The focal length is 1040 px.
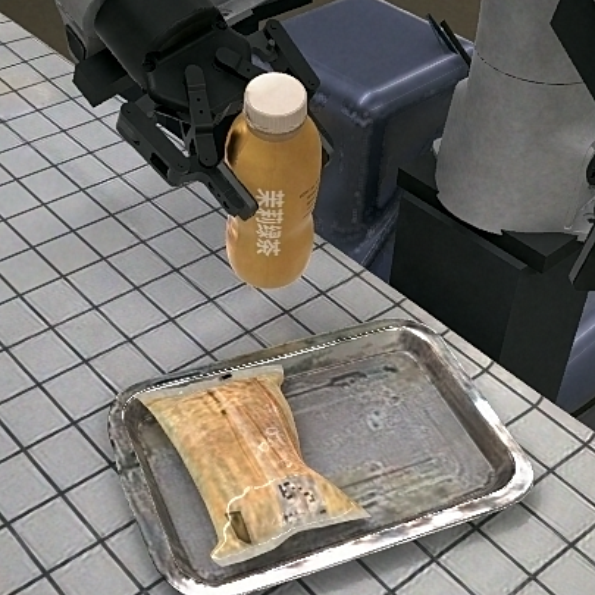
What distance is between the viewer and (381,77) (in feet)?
3.460

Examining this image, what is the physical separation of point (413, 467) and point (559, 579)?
118 mm

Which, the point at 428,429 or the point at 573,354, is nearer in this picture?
the point at 428,429

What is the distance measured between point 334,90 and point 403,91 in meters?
0.070

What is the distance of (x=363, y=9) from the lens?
3.844ft

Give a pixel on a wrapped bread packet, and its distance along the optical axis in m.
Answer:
(249, 413), 0.687 m

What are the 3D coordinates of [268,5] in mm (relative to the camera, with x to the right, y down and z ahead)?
(-34, -339, 1201)

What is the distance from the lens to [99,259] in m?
0.859

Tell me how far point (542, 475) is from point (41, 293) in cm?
40.8

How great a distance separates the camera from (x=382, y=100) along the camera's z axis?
1.034m

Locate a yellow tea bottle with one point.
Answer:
(266, 156)

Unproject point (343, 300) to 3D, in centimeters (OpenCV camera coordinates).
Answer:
(3.7, 0.2, 83.4)

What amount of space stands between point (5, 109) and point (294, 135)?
47.9 centimetres

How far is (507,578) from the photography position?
64.1 cm

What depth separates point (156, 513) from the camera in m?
0.645

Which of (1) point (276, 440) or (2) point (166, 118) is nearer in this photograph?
(1) point (276, 440)

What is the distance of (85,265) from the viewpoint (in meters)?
0.852

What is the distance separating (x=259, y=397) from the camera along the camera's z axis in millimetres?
701

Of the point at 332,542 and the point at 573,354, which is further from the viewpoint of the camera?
the point at 573,354
